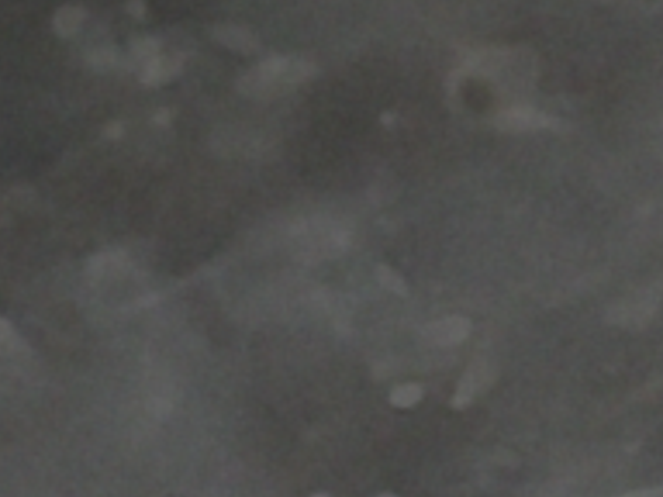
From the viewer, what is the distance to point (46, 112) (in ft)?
0.760

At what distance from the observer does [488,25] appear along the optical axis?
0.229 metres

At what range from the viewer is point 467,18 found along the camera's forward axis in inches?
9.01

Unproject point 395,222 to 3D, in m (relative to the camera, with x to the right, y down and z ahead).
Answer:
(0.009, -0.004, 0.238)

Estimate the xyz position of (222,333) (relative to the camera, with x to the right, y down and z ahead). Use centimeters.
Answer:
(-1.6, 1.3, 24.3)

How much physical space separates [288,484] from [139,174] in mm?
54

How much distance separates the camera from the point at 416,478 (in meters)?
0.251

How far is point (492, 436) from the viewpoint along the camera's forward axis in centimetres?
24.9

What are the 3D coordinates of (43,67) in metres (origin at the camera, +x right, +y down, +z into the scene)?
(-0.040, -0.025, 0.230)

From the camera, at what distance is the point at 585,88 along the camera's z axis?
232mm

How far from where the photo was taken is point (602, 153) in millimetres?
235

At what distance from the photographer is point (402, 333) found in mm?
243

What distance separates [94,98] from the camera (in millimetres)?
231
